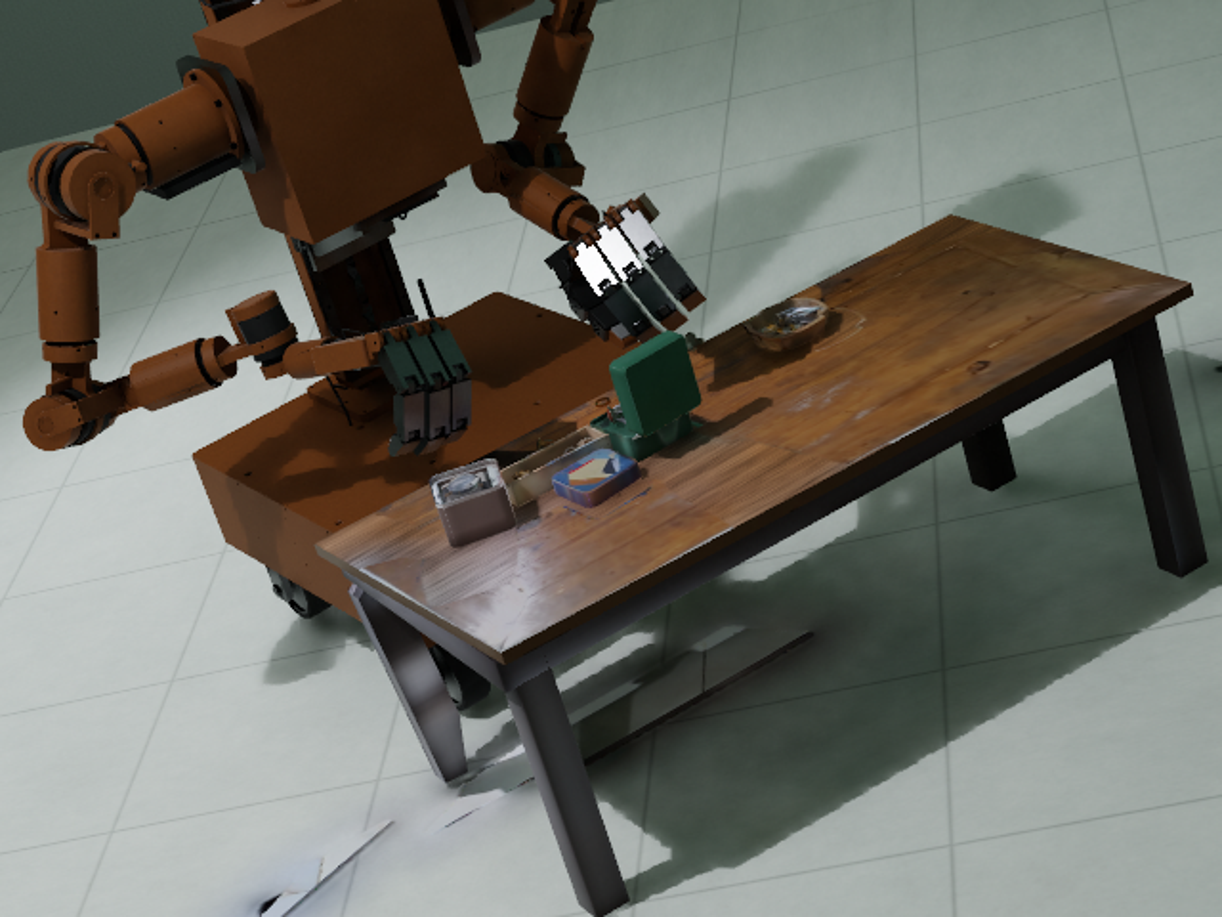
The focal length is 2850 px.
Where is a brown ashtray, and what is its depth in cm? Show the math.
Position in the image: (814, 329)
Edges: (754, 341), (826, 305)
Size in the image = sqrt((826 - 754)^2 + (341 - 305)^2) = 80 px
Real size: about 11.1 cm
Distance = focal length * real size / size in the image = 2850 * 11.1 / 80 = 395.4 cm
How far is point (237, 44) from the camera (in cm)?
380.1
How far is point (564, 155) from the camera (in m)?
4.25
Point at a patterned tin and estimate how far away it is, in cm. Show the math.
Position in the image: (606, 478)
Edges: (563, 497), (631, 458)
Size in the image = sqrt((631 - 563)^2 + (497 - 458)^2) = 78 px
Real size: about 10.0 cm
Distance = focal length * real size / size in the image = 2850 * 10.0 / 78 = 365.4 cm
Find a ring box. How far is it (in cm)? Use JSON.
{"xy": [537, 480], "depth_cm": 364.8}
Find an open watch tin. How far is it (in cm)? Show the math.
Position in the image: (461, 522)
Edges: (439, 514), (507, 491)
Size in the image = sqrt((507 - 439)^2 + (514 - 491)^2) = 72 px
Real size: about 9.0 cm
Distance = focal length * real size / size in the image = 2850 * 9.0 / 72 = 356.2 cm
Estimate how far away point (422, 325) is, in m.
3.63
